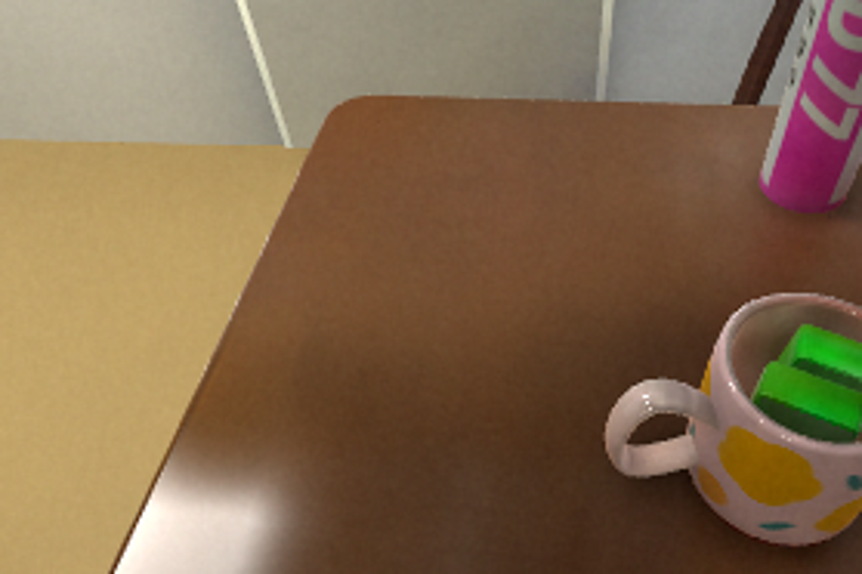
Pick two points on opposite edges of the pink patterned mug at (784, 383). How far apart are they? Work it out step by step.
Physical size ≈ 12.7 cm
Edges: (720, 514), (827, 296)
Size in pixels = sqrt((827 - 720)^2 + (514 - 296)^2) = 243 px
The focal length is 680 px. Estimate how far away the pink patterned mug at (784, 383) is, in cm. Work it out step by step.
Depth = focal length * physical size / size in pixels = 680 * 12.7 / 243 = 35.5 cm
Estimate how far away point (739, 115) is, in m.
0.634
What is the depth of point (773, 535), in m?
0.351
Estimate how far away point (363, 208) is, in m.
0.565
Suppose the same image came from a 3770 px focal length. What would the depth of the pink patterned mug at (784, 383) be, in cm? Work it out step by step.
Depth = focal length * physical size / size in pixels = 3770 * 12.7 / 243 = 197.0 cm
